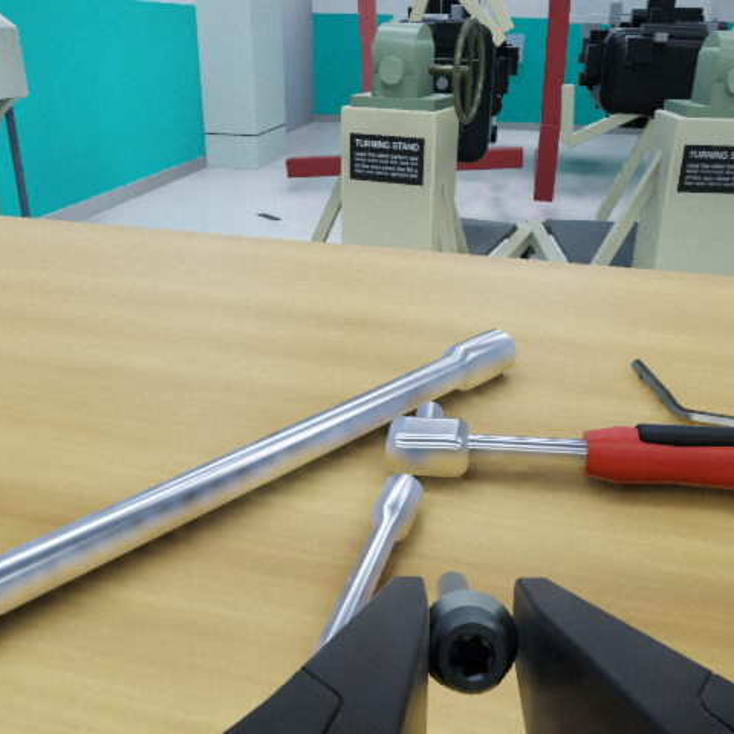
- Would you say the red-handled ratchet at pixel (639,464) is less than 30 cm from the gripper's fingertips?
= Yes
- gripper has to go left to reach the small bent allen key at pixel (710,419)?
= No
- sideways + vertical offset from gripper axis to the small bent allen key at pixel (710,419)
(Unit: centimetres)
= 12.5 right; 2.9 down
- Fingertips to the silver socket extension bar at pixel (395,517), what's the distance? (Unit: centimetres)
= 13.6
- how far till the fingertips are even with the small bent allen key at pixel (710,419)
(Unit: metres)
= 0.215
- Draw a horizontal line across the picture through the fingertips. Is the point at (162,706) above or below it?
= Below
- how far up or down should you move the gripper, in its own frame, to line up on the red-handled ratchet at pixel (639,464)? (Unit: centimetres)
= 3.1 down
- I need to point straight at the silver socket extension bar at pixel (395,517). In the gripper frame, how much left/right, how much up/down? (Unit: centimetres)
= 0.7 left; 3.8 down
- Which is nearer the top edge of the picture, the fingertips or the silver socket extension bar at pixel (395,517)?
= The silver socket extension bar at pixel (395,517)
